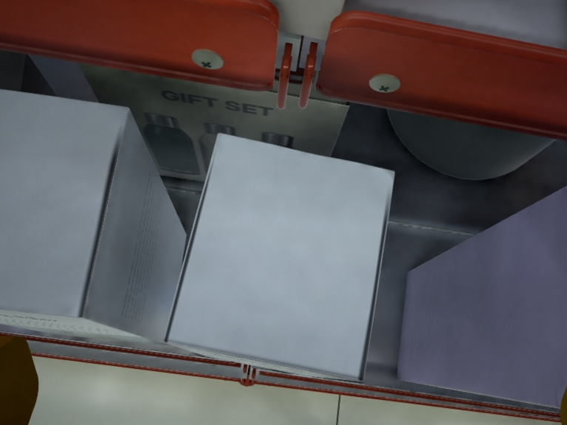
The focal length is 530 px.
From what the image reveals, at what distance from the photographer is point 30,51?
0.203m

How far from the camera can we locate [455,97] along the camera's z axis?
7.63 inches

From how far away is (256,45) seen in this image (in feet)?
0.589

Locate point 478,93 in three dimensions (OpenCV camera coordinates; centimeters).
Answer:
(7.0, -4.3, 18.9)

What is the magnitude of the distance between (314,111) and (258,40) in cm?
17.3

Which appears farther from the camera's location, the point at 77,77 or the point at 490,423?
the point at 490,423

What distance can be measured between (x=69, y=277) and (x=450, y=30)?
18.0 cm

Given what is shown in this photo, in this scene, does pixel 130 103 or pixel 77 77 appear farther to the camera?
pixel 77 77

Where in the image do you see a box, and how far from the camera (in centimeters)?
(322, 221), 24.6 centimeters

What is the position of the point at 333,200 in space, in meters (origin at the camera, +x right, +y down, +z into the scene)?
(0.024, -0.006, 0.250)

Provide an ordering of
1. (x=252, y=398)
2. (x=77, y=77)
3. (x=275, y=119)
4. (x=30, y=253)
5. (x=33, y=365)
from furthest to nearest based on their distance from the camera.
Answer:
(x=252, y=398) > (x=77, y=77) > (x=275, y=119) > (x=30, y=253) > (x=33, y=365)

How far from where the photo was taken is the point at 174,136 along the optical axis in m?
0.418

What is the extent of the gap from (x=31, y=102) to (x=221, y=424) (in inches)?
40.88

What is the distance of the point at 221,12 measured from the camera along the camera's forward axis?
0.166m

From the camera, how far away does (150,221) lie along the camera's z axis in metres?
0.335

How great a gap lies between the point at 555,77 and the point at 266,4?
0.320 ft

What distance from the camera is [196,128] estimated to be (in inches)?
15.66

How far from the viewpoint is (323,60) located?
7.31 inches
